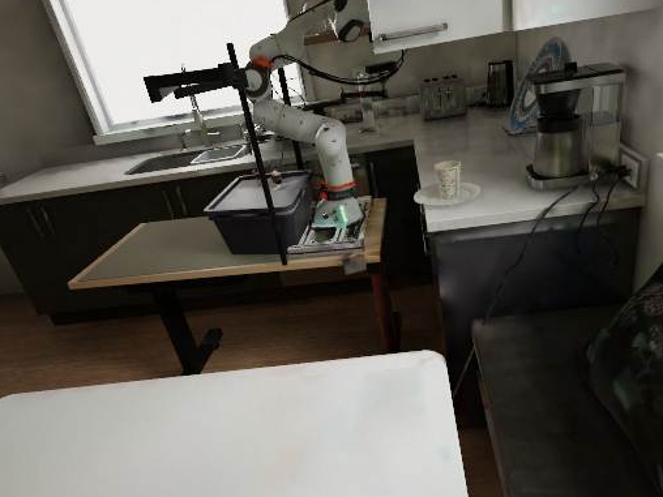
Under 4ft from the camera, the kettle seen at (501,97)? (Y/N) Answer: N
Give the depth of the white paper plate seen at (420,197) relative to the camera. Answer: 5.6ft
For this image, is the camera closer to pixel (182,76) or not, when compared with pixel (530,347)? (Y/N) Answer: Y
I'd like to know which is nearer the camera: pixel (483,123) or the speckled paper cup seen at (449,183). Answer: The speckled paper cup seen at (449,183)
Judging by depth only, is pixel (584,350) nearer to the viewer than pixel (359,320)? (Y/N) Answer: Y
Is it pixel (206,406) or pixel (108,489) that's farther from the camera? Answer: Pixel (206,406)
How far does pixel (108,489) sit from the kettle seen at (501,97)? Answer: 8.4ft
